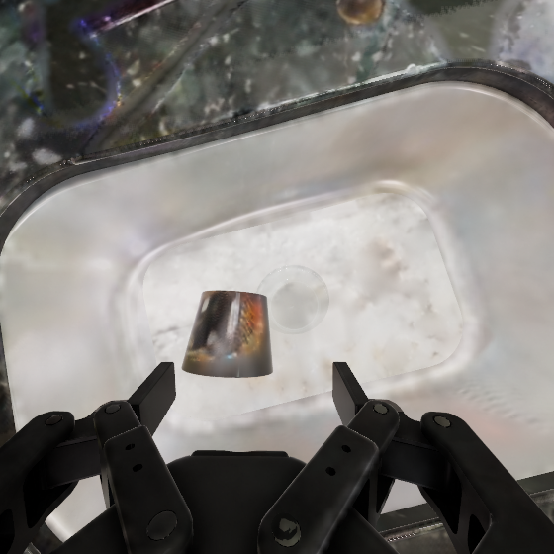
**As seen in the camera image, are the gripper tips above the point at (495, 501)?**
Yes.

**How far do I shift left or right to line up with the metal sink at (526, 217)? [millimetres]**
Right 248 mm.

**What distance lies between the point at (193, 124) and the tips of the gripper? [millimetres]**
About 179 mm.

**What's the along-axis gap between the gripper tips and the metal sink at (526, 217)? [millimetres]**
About 108 mm.

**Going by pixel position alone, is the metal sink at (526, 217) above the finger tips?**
Yes.

